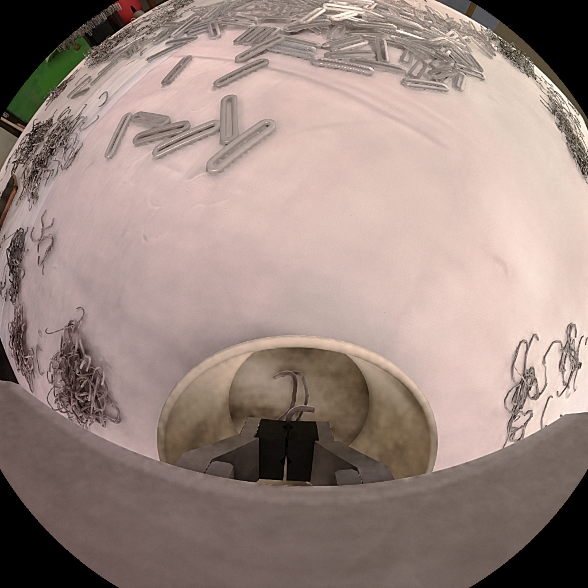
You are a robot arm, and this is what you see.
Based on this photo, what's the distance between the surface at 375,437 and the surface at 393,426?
21 mm
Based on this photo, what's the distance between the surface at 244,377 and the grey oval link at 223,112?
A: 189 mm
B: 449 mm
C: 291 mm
A
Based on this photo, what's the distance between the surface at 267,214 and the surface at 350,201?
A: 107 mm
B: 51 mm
B
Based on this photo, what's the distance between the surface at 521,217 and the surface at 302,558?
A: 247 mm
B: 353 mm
A
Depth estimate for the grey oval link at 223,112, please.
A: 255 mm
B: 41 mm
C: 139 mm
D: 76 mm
C
